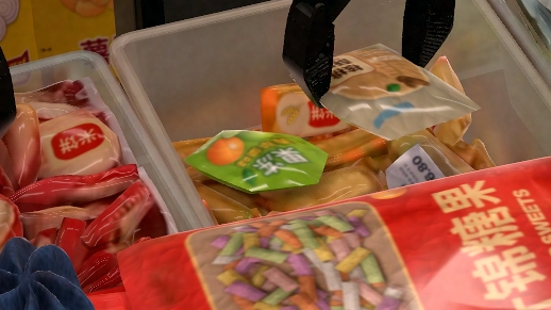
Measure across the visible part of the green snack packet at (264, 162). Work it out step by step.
Physical size ≈ 11.0 cm
Edges: (187, 157), (324, 167)
Size in pixels = √((324 - 187)² + (167 - 157)²) = 137 px
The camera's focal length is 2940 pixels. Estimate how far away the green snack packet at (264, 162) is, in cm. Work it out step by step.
Depth = focal length · physical size / size in pixels = 2940 · 11.0 / 137 = 236.1 cm
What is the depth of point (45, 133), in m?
2.221
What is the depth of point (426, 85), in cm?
214.9
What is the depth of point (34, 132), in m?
2.182
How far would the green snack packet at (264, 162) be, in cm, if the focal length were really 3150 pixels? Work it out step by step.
Depth = focal length · physical size / size in pixels = 3150 · 11.0 / 137 = 252.9 cm
